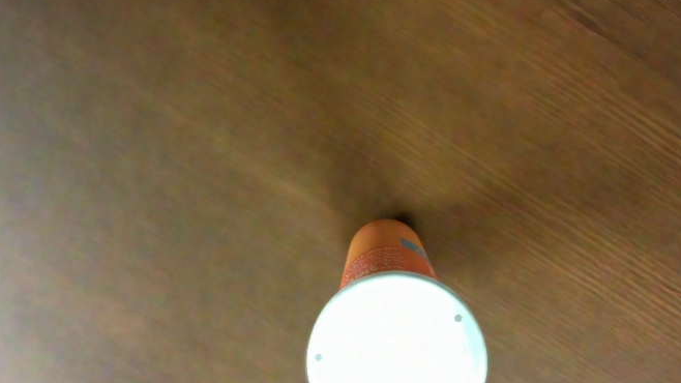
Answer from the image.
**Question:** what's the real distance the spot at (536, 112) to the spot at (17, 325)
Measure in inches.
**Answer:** The distance separating the spot at (536, 112) and the spot at (17, 325) is roughly 8.2 inches.

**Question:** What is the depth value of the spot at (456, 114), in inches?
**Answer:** The camera is separated from the spot at (456, 114) by 10.8 inches.

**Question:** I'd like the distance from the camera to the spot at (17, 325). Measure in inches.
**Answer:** The spot at (17, 325) appears at a camera distance of 11.3 inches.

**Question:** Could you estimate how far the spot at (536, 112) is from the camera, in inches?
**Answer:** The spot at (536, 112) has a depth from the camera of 10.7 inches.

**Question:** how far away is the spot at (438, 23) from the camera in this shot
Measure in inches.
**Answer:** From the viewpoint of this photo, the spot at (438, 23) is 10.7 inches away.

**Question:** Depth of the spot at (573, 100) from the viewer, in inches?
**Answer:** From the lens, the spot at (573, 100) is about 10.7 inches away.

